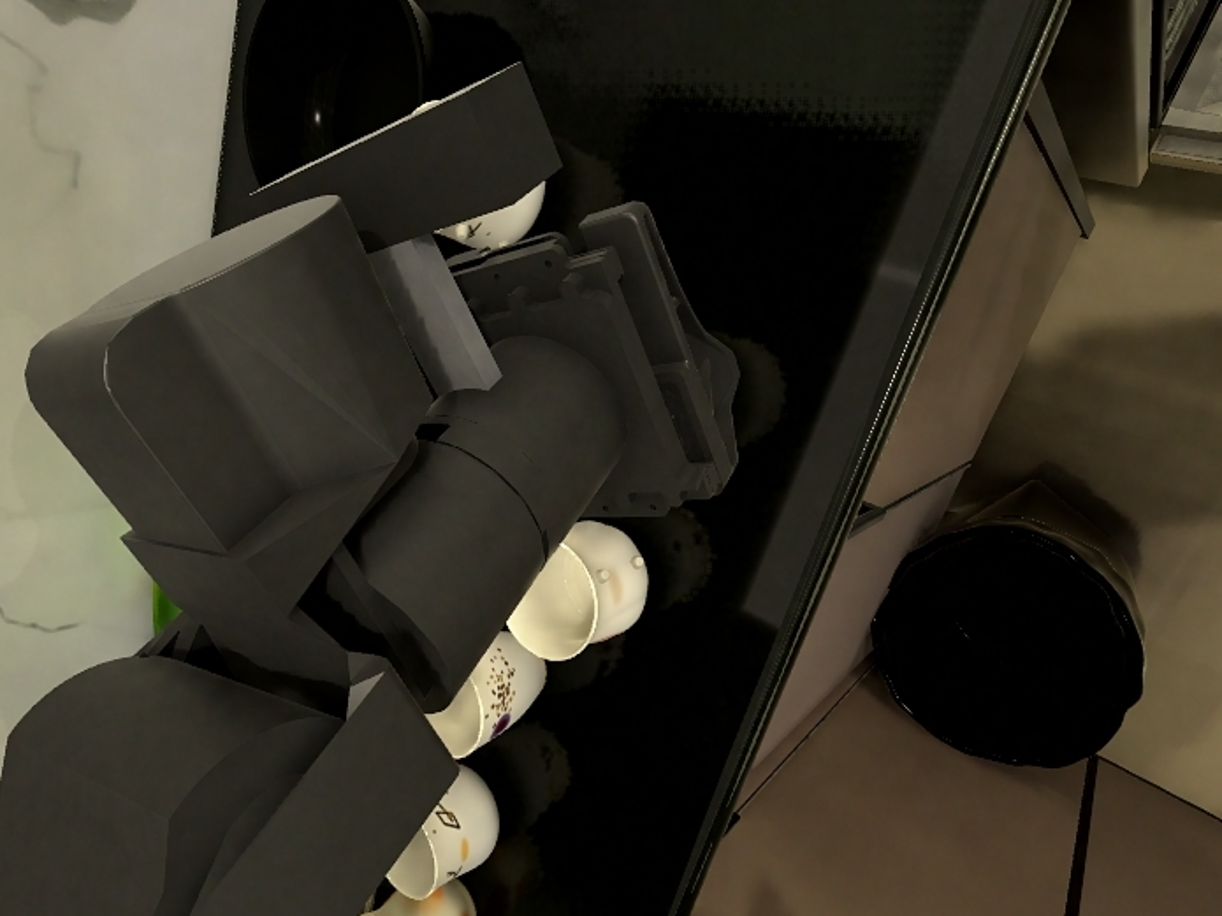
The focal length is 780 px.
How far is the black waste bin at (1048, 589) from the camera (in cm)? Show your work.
Physical size ≈ 32.2 cm
Edges: (932, 734), (1105, 536)
Size in the image = √((1105 − 932)² + (734 − 536)²) = 263 px
Depth = focal length × physical size / size in the image = 780 × 32.2 / 263 = 95.5 cm
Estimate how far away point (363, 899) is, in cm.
15.1
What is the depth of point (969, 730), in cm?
94.9
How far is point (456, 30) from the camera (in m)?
0.477
